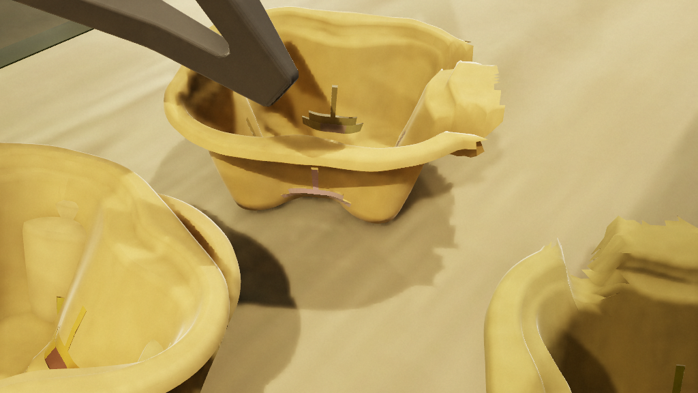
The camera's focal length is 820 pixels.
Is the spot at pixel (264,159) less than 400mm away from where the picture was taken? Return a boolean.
true

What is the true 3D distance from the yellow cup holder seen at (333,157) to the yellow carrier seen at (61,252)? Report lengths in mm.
82

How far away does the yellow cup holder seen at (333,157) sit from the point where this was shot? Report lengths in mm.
246

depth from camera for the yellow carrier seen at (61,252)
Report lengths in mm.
218

